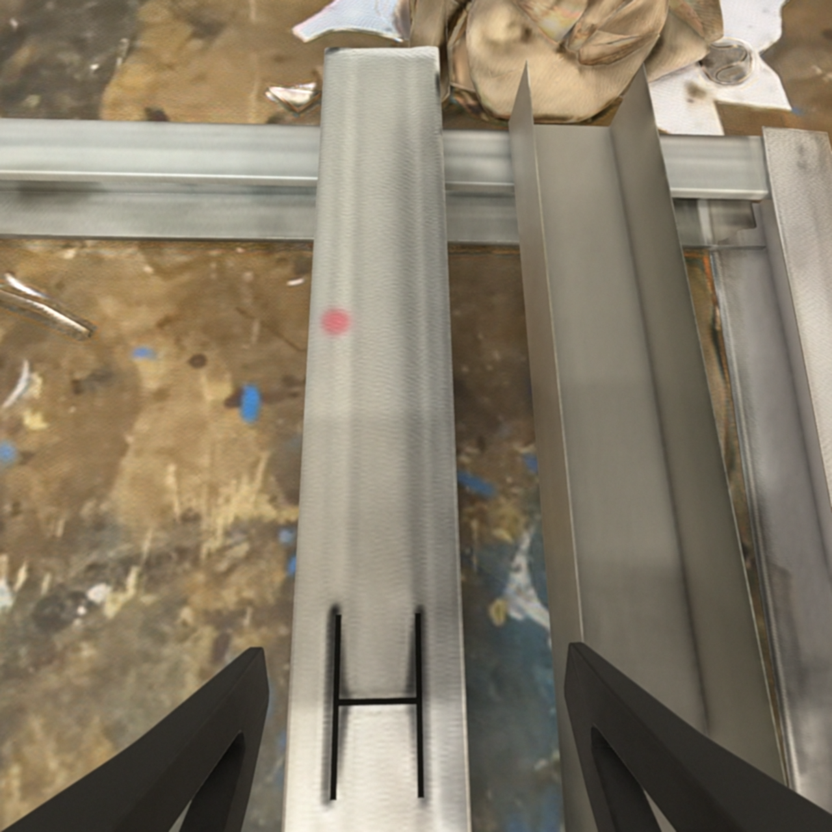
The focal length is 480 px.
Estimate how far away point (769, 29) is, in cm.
34.3
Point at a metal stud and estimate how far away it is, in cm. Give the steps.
Location: (373, 527)
Opposite edges: (302, 439), (454, 439)
Span in pixels = 454 - 302 = 152 px
Real span ≈ 5.0 cm
Depth = focal length · real span / span in pixels = 480 · 5.0 / 152 = 15.8 cm
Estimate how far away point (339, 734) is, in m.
0.13
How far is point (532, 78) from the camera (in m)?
0.29
